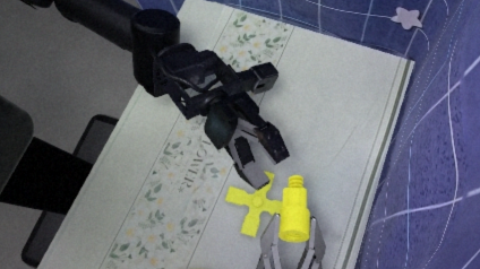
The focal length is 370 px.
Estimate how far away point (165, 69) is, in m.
0.532
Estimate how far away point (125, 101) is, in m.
1.675
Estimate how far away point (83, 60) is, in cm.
176.3
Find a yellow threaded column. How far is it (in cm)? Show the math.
Pixel: (298, 219)
Opposite edges: (294, 175), (294, 241)
Span in pixels = 241 - 175 = 66 px
True span: about 9.1 cm
Distance = focal length * true span / span in pixels = 370 * 9.1 / 66 = 51.0 cm
